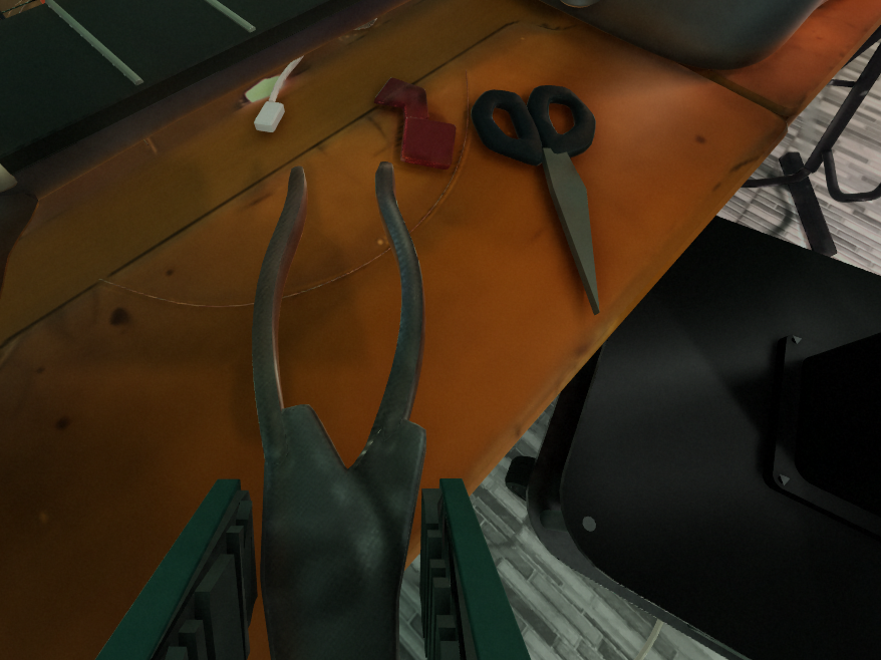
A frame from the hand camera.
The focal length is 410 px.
The lateral move that lines the hand up with the red tag seen at (416, 135) is 27mm to the right.
Measured against the claw, the black handled scissors seen at (530, 136) lies right.
In the camera picture, the vertical way to aim at the red tag seen at (416, 135) is up.
In my own camera frame, to point at the black handled scissors seen at (530, 136) I have to go up.
